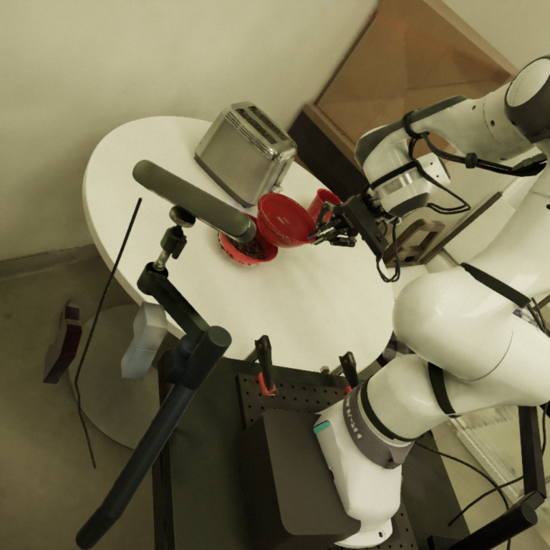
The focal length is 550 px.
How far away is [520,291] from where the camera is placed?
651 mm

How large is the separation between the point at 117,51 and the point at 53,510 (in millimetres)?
1223

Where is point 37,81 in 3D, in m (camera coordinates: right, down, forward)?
(-0.573, -0.468, 1.325)

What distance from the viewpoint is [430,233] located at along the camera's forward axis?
2.181 meters

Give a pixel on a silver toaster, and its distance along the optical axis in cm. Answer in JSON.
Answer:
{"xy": [258, 167], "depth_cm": 142.3}

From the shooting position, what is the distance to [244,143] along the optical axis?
4.640 feet

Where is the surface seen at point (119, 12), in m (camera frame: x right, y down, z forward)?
(-0.372, -0.630, 1.318)

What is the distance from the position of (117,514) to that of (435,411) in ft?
1.390

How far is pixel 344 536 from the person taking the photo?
2.564ft

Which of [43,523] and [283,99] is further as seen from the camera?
[283,99]

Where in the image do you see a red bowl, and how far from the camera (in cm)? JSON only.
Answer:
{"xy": [288, 210], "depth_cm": 137.4}

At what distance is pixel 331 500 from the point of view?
79.8 cm

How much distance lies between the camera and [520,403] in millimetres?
723

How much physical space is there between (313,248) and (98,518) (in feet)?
3.384

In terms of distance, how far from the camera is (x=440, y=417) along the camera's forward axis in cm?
74.8

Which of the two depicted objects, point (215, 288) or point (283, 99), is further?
point (283, 99)

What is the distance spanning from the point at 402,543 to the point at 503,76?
58.69 inches

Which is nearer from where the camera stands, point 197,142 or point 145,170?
point 145,170

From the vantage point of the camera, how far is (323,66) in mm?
2069
